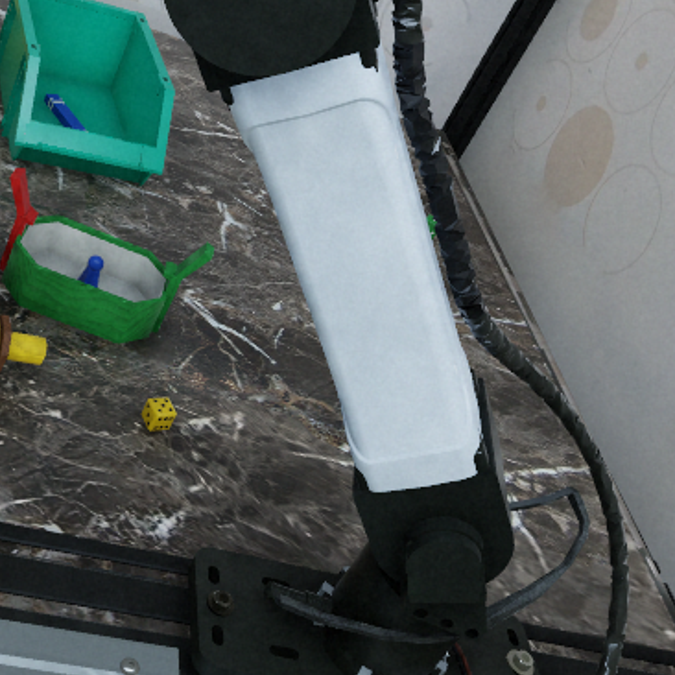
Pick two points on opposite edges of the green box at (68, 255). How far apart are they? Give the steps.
Actual size: about 11.3 cm
Endpoints: (11, 232), (172, 298)
Size in pixels = sqrt((172 - 11)^2 + (298 - 232)^2) = 174 px
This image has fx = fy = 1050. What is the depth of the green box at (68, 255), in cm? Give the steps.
Distance from the camera = focal length * actual size / size in pixels = 1050 * 11.3 / 174 = 68.2 cm
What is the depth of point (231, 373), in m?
0.711
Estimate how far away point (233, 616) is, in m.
0.518
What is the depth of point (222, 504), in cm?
61.1
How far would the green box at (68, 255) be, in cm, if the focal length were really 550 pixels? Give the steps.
Distance from the camera = focal length * actual size / size in pixels = 550 * 11.3 / 174 = 35.7 cm
